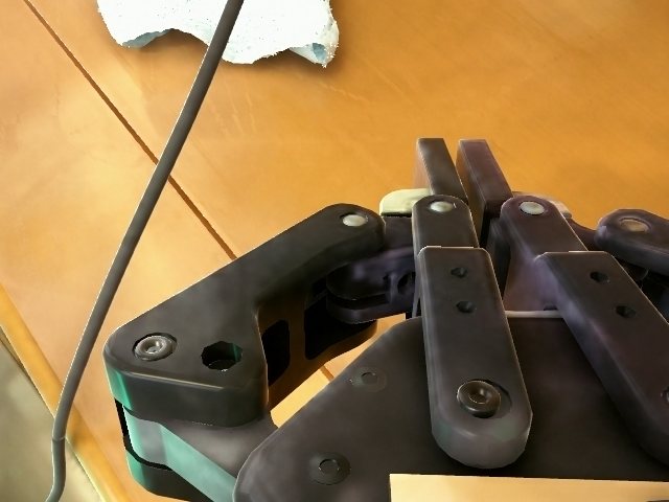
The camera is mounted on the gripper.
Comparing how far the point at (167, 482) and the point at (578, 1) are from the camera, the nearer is the point at (167, 482).
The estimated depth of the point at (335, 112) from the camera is 30 centimetres.
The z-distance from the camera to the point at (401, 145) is 29 centimetres.
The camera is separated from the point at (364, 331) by 13 centimetres.
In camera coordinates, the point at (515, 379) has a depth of 8 centimetres.
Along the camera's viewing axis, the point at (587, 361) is 9 centimetres out.
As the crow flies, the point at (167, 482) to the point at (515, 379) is 5 centimetres.
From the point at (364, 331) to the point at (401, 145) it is 18 centimetres.
